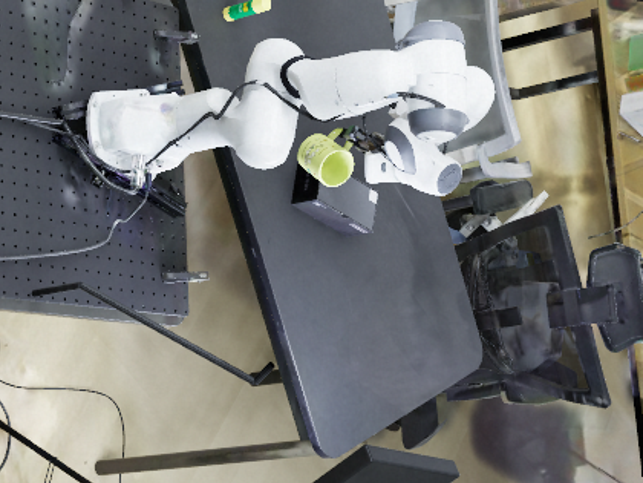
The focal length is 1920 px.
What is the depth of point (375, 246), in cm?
444.7
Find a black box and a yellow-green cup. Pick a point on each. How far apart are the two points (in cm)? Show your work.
Black box: at (310, 190), depth ≈ 421.2 cm
Yellow-green cup: at (316, 154), depth ≈ 407.2 cm
Difference across the image ≈ 7.1 cm
Depth difference = 421.2 - 407.2 = 14.0 cm
Total distance = √(difference across the image² + depth difference²) = √(7.1² + 14.0²) = 15.7 cm
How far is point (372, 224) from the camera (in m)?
4.325
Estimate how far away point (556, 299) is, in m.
4.655
